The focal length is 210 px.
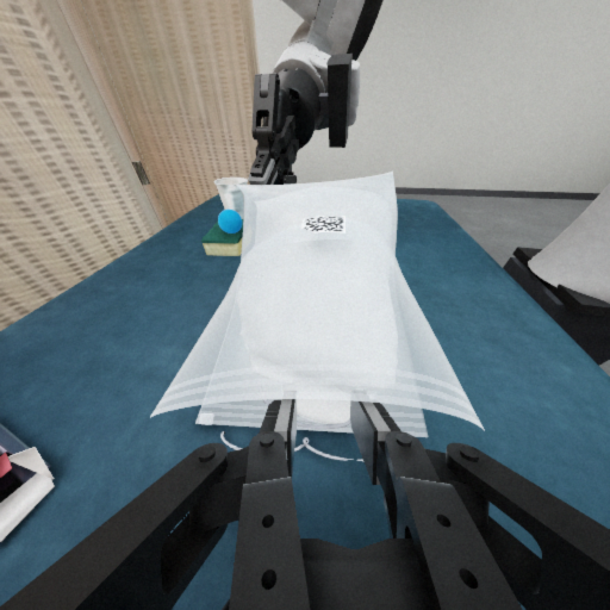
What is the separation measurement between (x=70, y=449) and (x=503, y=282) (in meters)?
0.565

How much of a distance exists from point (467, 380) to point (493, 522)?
187 mm

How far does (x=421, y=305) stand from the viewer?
30.3 cm

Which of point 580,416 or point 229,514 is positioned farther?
point 580,416

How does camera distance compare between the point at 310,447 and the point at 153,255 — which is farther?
the point at 153,255

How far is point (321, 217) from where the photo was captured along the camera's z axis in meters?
0.191

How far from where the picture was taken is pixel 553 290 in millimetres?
326

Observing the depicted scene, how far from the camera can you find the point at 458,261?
1.291 ft

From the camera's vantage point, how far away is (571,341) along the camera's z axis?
25.5 centimetres

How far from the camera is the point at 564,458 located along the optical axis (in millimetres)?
169

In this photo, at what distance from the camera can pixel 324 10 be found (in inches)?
10.20

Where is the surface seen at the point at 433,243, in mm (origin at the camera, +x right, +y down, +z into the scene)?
(273, -131, 448)

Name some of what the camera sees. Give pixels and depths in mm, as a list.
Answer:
- translucent white bag (286,277): 153 mm
- blue ball (234,222): 396 mm

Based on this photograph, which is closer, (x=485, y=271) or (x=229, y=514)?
(x=229, y=514)

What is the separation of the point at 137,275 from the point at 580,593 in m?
0.479

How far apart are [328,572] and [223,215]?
0.442m

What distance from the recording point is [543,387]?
0.695 ft

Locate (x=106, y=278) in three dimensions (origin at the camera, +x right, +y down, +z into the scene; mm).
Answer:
(-335, -45, 355)
